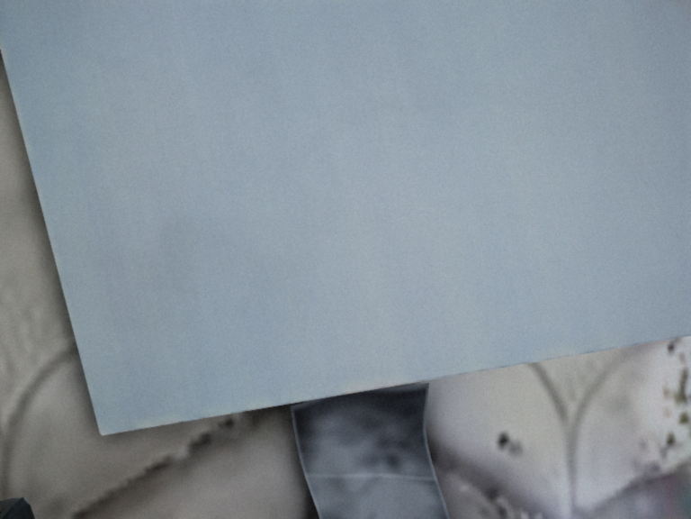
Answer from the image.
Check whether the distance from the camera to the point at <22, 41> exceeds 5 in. yes
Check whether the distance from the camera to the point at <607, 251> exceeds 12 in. no
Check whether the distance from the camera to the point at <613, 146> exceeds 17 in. no
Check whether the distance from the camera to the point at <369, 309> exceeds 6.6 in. yes
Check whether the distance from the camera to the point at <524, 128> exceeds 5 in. yes
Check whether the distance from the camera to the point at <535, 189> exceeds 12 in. no
